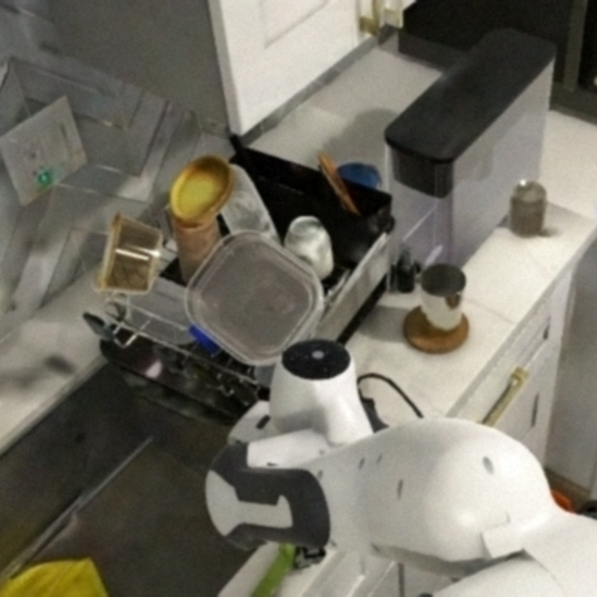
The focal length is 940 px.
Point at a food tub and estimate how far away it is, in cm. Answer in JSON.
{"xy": [239, 312], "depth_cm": 121.1}
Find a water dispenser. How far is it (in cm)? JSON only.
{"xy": [429, 129], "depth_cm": 135.2}
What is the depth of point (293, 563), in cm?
114.6
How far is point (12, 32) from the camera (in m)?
1.231
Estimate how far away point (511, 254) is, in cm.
154.3
